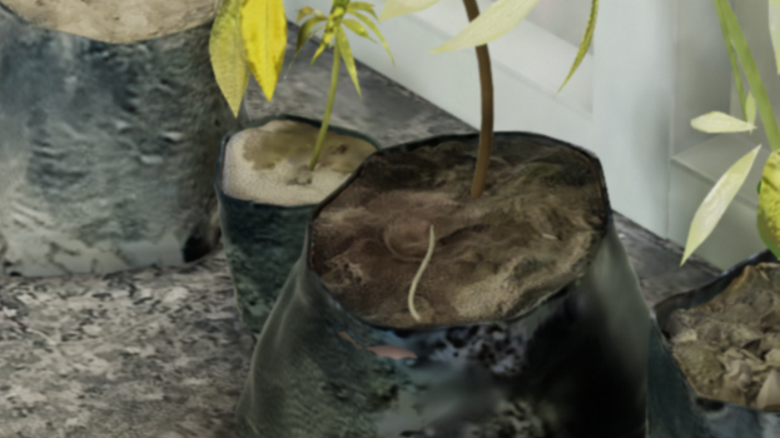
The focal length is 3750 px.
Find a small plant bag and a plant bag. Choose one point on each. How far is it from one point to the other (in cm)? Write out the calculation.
Small plant bag: pixel (271, 202), depth ≈ 149.3 cm
Plant bag: pixel (525, 337), depth ≈ 137.2 cm
Difference in the image plane ≈ 10.2 cm
Depth difference = 149.3 - 137.2 = 12.1 cm
Distance = sqrt(difference in the image plane^2 + depth difference^2) = sqrt(10.2^2 + 12.1^2) = 15.8 cm
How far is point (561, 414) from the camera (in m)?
1.405
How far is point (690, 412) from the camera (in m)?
1.325
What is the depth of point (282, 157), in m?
1.522
